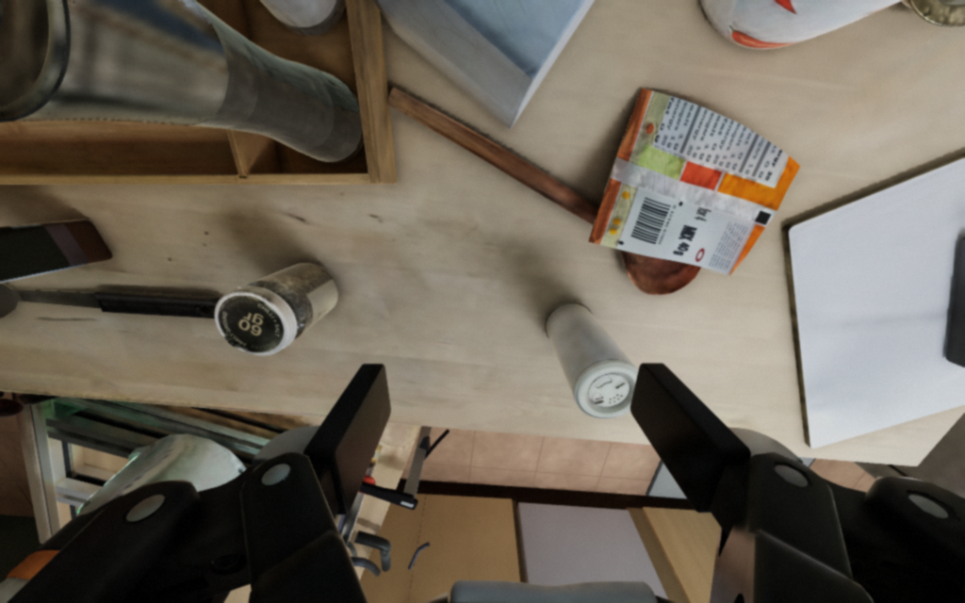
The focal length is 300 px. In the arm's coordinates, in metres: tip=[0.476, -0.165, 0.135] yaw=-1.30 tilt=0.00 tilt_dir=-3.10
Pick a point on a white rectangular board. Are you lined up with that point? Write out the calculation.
White rectangular board: pixel (890, 285)
Where the gripper would land: (493, 256)
Error right in the picture ≈ 0.385 m
Error up in the picture ≈ -0.026 m
Picture right, in the arm's axes = (cos(yaw), sin(yaw)) = (cos(-1.30), sin(-1.30)) = (0.267, -0.964)
Picture up, in the arm's axes = (-sin(yaw), cos(yaw)) = (0.964, 0.267)
Move = error right × picture right + error up × picture up = 0.385 × (0.267, -0.964) + (-0.026) × (0.964, 0.267) = (0.078, -0.378) m
Target = tip + move = (0.476, -0.165) + (0.078, -0.378) = (0.554, -0.543) m
Length of the move = √(0.078² + (-0.378)²) = 0.386 m
Lined up (within 0.02 m)? 0.386 ≥ 0.02, so no
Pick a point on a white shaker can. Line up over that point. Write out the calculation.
White shaker can: pixel (576, 330)
Where the gripper would land: (493, 256)
Error right in the picture ≈ 0.069 m
Error up in the picture ≈ -0.049 m
Picture right, in the arm's axes = (cos(yaw), sin(yaw)) = (cos(-1.30), sin(-1.30)) = (0.267, -0.964)
Picture up, in the arm's axes = (-sin(yaw), cos(yaw)) = (0.964, 0.267)
Move = error right × picture right + error up × picture up = 0.069 × (0.267, -0.964) + (-0.049) × (0.964, 0.267) = (-0.029, -0.080) m
Target = tip + move = (0.476, -0.165) + (-0.029, -0.080) = (0.447, -0.245) m
Length of the move = √((-0.029)² + (-0.080)²) = 0.085 m
Lined up to begin with (within 0.02 m)? 0.085 ≥ 0.02, so no
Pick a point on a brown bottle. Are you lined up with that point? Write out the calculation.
Brown bottle: pixel (18, 260)
Where the gripper would land: (493, 256)
Error right in the picture ≈ -0.364 m
Error up in the picture ≈ 0.011 m
Picture right, in the arm's axes = (cos(yaw), sin(yaw)) = (cos(-1.30), sin(-1.30)) = (0.267, -0.964)
Picture up, in the arm's axes = (-sin(yaw), cos(yaw)) = (0.964, 0.267)
Move = error right × picture right + error up × picture up = -0.364 × (0.267, -0.964) + 0.011 × (0.964, 0.267) = (-0.087, 0.354) m
Target = tip + move = (0.476, -0.165) + (-0.087, 0.354) = (0.389, 0.189) m
Length of the move = √((-0.087)² + 0.354²) = 0.365 m
Lined up (within 0.02 m)? 0.365 ≥ 0.02, so no
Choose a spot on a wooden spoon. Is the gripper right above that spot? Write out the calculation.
Wooden spoon: pixel (443, 122)
Where the gripper would land: (493, 256)
Error right in the picture ≈ -0.041 m
Error up in the picture ≈ 0.110 m
Picture right, in the arm's axes = (cos(yaw), sin(yaw)) = (cos(-1.30), sin(-1.30)) = (0.267, -0.964)
Picture up, in the arm's axes = (-sin(yaw), cos(yaw)) = (0.964, 0.267)
Move = error right × picture right + error up × picture up = -0.041 × (0.267, -0.964) + 0.110 × (0.964, 0.267) = (0.095, 0.069) m
Target = tip + move = (0.476, -0.165) + (0.095, 0.069) = (0.571, -0.096) m
Length of the move = √(0.095² + 0.069²) = 0.117 m
Lined up (within 0.02 m)? 0.117 ≥ 0.02, so no
